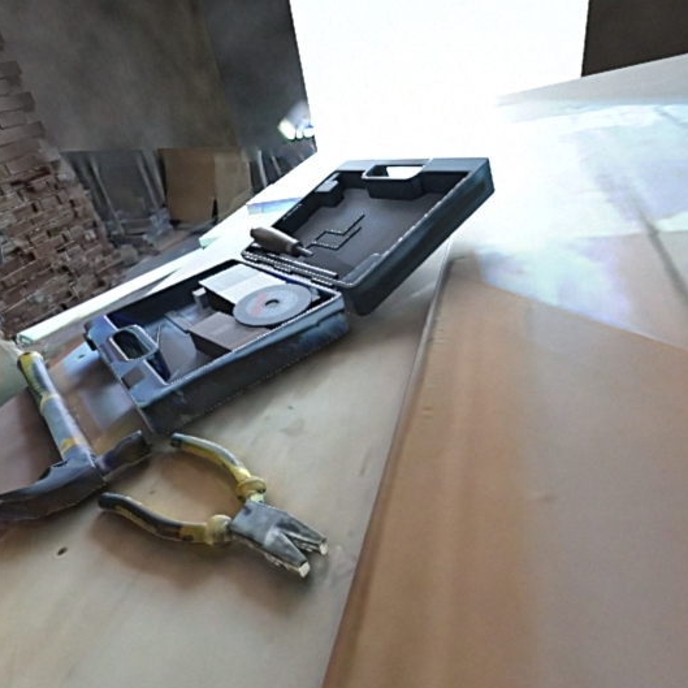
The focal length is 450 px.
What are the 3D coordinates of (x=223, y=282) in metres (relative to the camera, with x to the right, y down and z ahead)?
(-0.155, -0.078, 0.569)

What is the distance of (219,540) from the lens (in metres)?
0.268

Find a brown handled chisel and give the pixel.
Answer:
[269,241]

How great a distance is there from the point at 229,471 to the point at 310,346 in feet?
0.574

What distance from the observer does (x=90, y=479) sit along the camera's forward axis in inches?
12.90

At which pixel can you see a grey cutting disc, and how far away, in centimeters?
(295,306), 48.2 centimeters

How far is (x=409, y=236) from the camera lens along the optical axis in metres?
0.501

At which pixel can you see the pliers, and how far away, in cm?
(273, 537), 26.2 cm

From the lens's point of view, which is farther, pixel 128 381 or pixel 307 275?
pixel 307 275

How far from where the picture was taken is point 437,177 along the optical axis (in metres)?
0.581

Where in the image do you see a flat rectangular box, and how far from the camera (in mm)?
(250, 278), 566 mm

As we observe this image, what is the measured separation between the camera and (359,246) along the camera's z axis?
0.589m

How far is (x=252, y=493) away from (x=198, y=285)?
1.335ft

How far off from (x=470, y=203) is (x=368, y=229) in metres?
0.127

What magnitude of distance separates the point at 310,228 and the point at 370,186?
0.334 ft

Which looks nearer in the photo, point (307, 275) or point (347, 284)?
point (347, 284)

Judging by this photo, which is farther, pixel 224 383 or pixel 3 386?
pixel 3 386

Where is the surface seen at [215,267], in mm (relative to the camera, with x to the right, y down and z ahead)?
(-184, -109, 635)

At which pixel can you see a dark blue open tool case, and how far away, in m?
(364, 221), 0.629 m

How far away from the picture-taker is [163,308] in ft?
1.977

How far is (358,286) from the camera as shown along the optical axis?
47.7 cm

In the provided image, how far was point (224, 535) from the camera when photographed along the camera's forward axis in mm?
270
